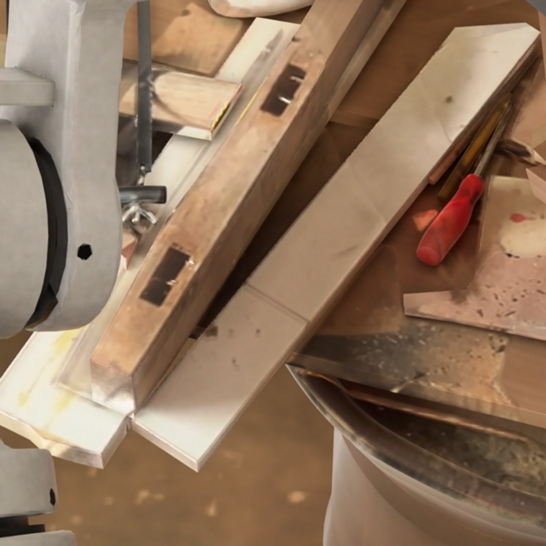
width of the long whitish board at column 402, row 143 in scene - 6 centimetres
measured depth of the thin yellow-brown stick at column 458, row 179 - 139 centimetres
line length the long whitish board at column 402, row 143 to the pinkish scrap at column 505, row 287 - 14 centimetres
